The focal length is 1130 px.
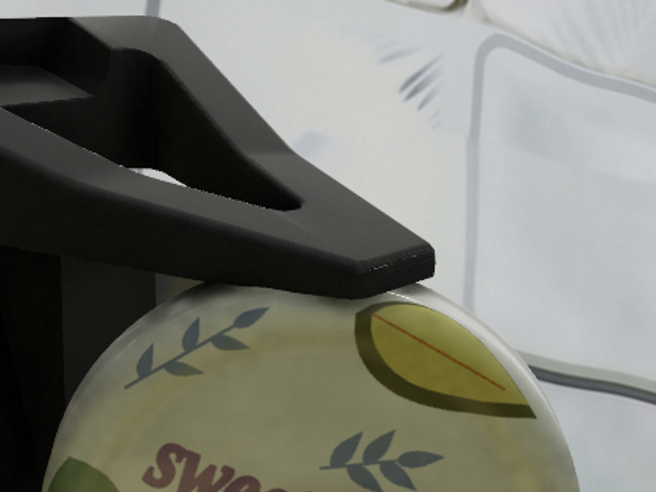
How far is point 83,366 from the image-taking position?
182 mm

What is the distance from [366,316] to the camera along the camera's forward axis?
0.113 metres

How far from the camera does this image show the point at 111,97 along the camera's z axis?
15.8 cm

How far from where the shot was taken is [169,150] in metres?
0.159

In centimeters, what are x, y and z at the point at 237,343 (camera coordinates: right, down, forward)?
(-0.9, 1.0, 11.3)

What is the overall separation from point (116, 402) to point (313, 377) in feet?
0.067

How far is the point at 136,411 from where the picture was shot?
0.115 metres

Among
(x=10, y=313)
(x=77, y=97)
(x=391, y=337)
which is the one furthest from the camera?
(x=10, y=313)

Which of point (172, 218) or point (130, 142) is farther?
point (130, 142)

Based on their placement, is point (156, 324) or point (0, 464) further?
point (0, 464)

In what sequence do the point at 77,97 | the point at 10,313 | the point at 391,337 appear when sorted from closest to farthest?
the point at 391,337 → the point at 77,97 → the point at 10,313

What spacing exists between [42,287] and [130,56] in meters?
0.043

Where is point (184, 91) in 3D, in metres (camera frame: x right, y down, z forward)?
(-0.019, -0.021, 0.153)

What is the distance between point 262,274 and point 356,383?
15mm

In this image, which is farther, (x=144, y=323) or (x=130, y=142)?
(x=130, y=142)

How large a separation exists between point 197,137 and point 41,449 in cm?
6.9

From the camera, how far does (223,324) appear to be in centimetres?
11.3

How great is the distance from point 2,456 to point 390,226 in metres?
0.108

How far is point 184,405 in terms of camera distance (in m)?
0.115

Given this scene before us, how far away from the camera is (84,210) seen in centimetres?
11.8

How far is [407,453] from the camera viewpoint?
11.7cm

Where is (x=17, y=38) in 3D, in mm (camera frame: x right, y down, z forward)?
(-43, -29, 156)
